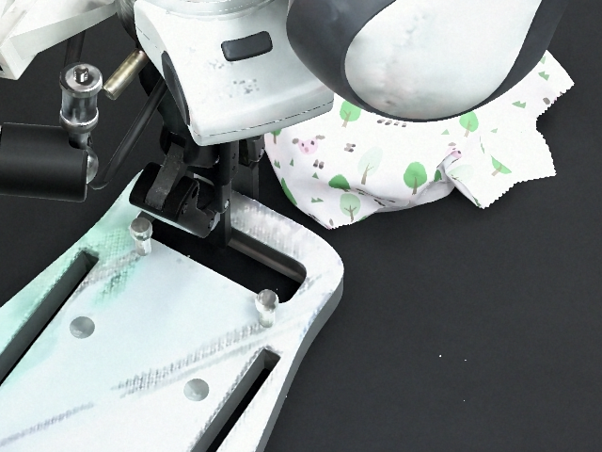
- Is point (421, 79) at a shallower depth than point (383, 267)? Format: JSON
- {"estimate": true}
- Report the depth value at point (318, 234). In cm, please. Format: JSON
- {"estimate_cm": 103.2}
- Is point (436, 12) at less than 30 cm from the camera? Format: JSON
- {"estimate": false}
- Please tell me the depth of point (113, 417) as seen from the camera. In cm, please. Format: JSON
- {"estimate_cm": 93.6}
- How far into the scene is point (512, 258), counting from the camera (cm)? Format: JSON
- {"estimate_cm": 102.7}
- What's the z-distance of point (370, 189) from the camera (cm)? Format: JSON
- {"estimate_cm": 102.0}
